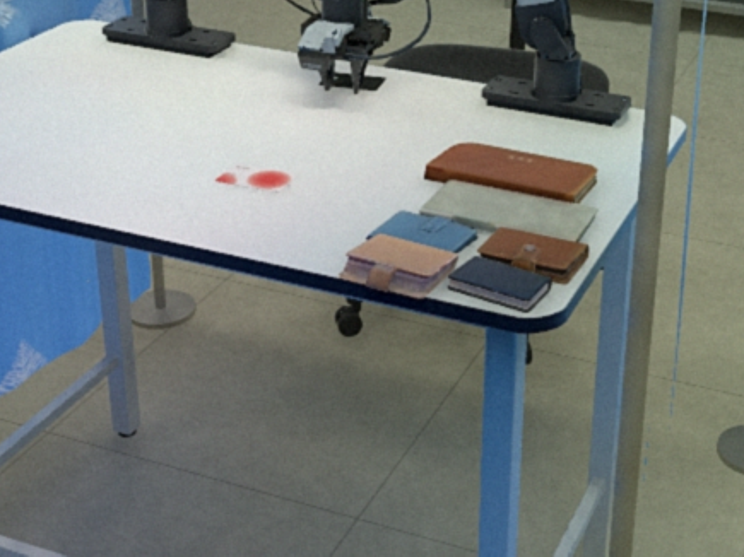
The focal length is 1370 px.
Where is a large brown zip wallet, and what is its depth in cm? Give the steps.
Pixel: (522, 180)
Edges: (433, 158), (596, 184)
Apparent span = sqrt((596 - 433)^2 + (184 - 158)^2) = 165 px
Real span: about 20.1 cm
Distance = focal length * real span / apparent span = 1370 * 20.1 / 165 = 166.9 cm
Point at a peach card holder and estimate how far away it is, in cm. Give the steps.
Pixel: (383, 255)
Edges: (346, 252), (444, 278)
Apparent span = sqrt((444 - 346)^2 + (278 - 252)^2) = 101 px
Real span: about 10.6 cm
Distance = focal length * real span / apparent span = 1370 * 10.6 / 101 = 143.8 cm
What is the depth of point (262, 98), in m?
1.89
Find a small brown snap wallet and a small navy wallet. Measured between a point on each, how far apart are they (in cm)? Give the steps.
Small brown snap wallet: pixel (532, 248), depth: about 146.1 cm
Small navy wallet: pixel (481, 274), depth: about 141.6 cm
Gap in the image plane: about 5.9 cm
Depth gap = 146.1 - 141.6 = 4.5 cm
Total distance = sqrt(gap in the image plane^2 + depth gap^2) = sqrt(5.9^2 + 4.5^2) = 7.4 cm
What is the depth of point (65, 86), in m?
1.91
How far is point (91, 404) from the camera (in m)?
2.48
